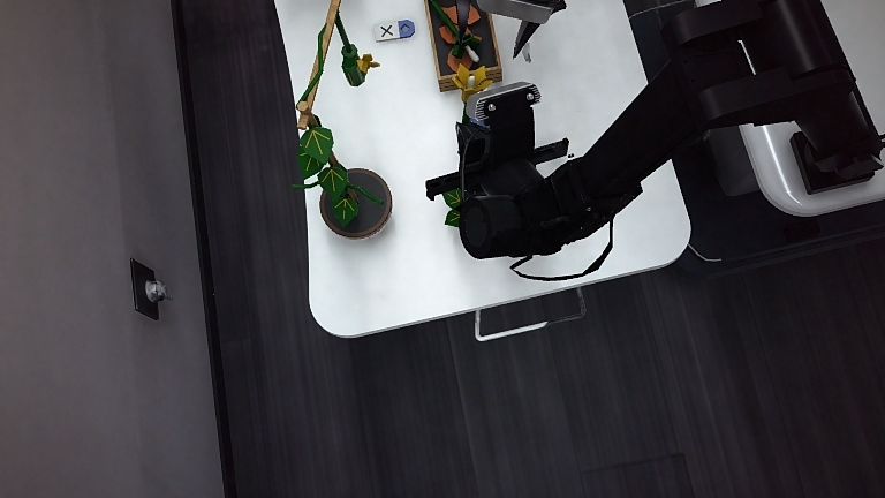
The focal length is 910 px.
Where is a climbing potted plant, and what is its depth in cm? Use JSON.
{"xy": [349, 195], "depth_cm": 103.1}
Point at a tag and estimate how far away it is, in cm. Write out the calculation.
Location: (382, 34)
Edge pixels: (374, 33), (414, 27)
Size in the image = √((414 − 374)² + (33 − 27)²) = 40 px
True size ≈ 5.3 cm
Distance from the camera = focal length × true size ÷ size in the image = 910 × 5.3 ÷ 40 = 120.6 cm
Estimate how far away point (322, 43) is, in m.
0.83
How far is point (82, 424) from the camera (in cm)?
114.8
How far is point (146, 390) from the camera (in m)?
1.38
